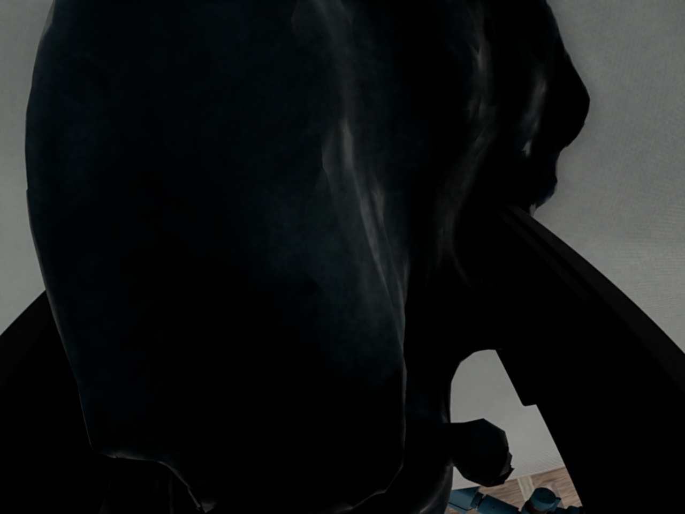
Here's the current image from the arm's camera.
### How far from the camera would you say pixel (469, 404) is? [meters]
It's about 0.150 meters away.

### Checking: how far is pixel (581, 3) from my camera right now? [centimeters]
Roughly 6.8 centimeters from the viewpoint.

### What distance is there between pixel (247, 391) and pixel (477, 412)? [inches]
About 6.6 inches, straight-line.

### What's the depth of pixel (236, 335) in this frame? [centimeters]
2.0 centimeters from the camera.

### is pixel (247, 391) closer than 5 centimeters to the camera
yes

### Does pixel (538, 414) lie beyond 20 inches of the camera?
no

